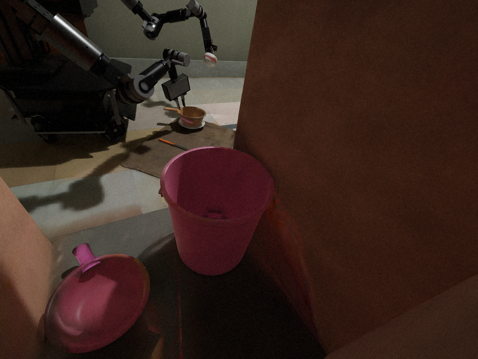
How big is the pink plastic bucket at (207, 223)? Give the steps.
Physical size: about 38.1 cm
Edges: (180, 257), (235, 149)
Size in the image = sqrt((235 - 180)^2 + (257 - 149)^2) = 121 px
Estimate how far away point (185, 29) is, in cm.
191.5
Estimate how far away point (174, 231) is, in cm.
62.4
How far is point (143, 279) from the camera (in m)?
0.608
